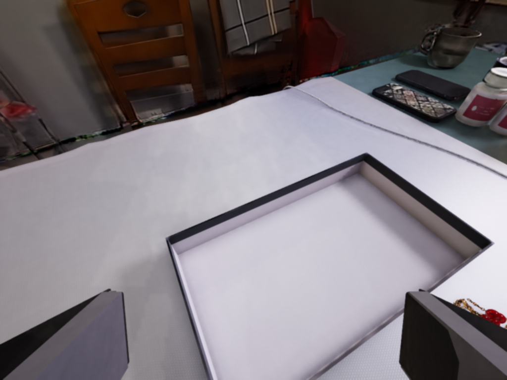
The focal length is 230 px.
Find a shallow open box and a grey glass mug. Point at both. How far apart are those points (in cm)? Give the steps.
Shallow open box: at (303, 268), depth ≈ 26.7 cm
Grey glass mug: at (442, 53), depth ≈ 62.3 cm
Gap across the image ≈ 65.9 cm
Depth gap = 62.3 - 26.7 = 35.6 cm
Total distance = √(gap across the image² + depth gap²) = √(65.9² + 35.6²) = 74.9 cm
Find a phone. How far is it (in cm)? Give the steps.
Pixel: (399, 100)
Edge pixels: (376, 88), (449, 117)
Apparent size = √((449 - 376)² + (117 - 88)²) = 79 px
True size ≈ 16.9 cm
Distance = focal length · true size / apparent size = 230 · 16.9 / 79 = 49.2 cm
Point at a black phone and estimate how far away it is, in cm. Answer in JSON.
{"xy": [435, 88], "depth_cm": 54.6}
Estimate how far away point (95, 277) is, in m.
0.269
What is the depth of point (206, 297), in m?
0.248
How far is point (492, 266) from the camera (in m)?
0.265
